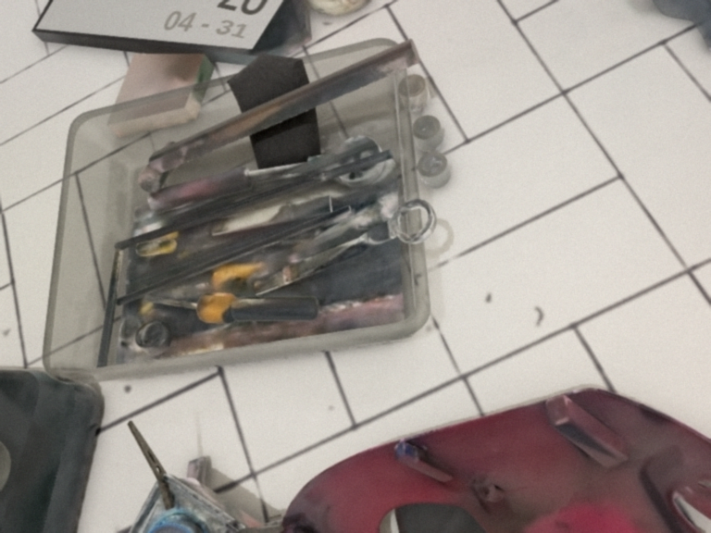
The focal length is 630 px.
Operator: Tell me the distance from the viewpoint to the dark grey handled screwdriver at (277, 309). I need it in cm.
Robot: 54.5
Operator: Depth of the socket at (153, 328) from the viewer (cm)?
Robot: 58.8
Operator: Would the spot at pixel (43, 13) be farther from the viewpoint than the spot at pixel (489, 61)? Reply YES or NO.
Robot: YES.
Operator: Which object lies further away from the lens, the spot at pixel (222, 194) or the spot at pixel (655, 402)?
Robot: spot at pixel (222, 194)
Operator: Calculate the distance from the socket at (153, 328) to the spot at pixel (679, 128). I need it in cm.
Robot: 50.4
